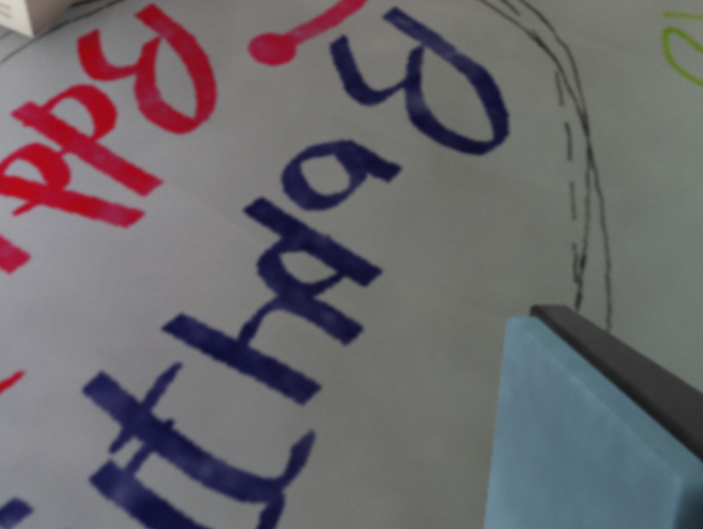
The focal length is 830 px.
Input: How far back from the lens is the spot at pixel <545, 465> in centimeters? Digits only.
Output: 8.6
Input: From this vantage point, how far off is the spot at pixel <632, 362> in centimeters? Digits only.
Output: 8.2
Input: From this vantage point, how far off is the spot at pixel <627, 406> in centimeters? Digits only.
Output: 7.4
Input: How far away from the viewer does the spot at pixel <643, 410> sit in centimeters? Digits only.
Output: 7.3
